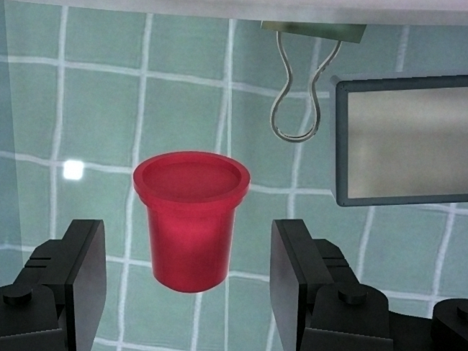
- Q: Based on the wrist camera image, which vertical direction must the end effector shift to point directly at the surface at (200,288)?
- Go down to aim at the surface at (200,288).
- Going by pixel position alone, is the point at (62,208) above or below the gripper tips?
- The point at (62,208) appears above the gripper tips in the picture.
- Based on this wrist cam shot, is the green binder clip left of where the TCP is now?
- No
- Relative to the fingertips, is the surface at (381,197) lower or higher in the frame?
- In the frame, the surface at (381,197) appears higher than the fingertips.
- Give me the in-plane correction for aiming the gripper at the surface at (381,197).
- Needs 4.9 cm right and 1.1 cm up to point at the surface at (381,197).
